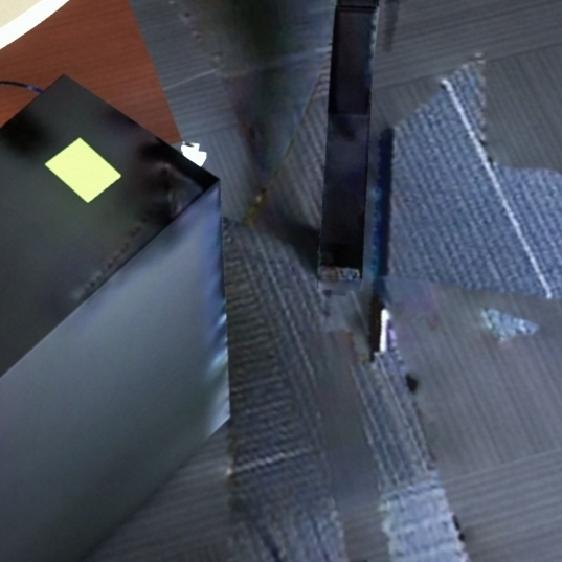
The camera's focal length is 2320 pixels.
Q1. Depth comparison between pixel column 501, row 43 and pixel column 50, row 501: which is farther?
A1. pixel column 501, row 43

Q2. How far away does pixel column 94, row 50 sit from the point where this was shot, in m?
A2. 3.24

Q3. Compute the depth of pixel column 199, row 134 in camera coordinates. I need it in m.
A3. 3.15

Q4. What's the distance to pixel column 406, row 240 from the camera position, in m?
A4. 3.04

